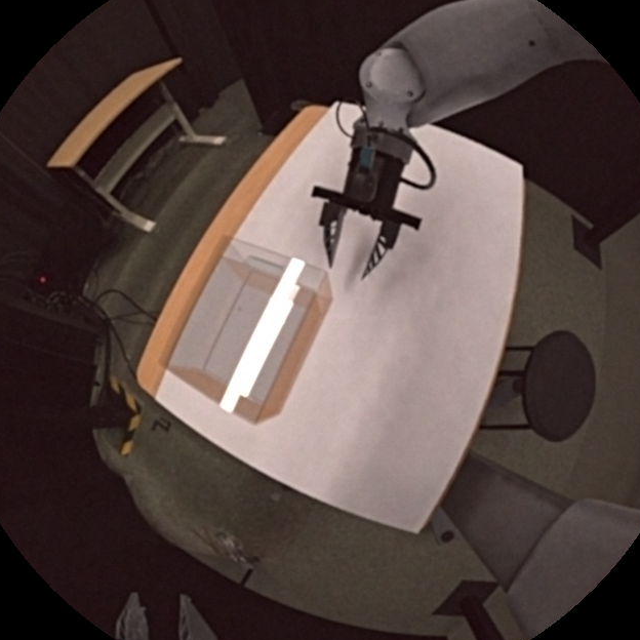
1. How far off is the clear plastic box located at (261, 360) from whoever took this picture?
11.1in
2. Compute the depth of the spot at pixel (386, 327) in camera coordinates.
15.2in
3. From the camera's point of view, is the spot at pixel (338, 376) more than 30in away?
Nope
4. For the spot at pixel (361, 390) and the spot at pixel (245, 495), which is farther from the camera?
The spot at pixel (245, 495)
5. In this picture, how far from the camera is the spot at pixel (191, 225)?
51.9in
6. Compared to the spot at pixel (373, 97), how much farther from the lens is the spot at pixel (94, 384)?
35.7in
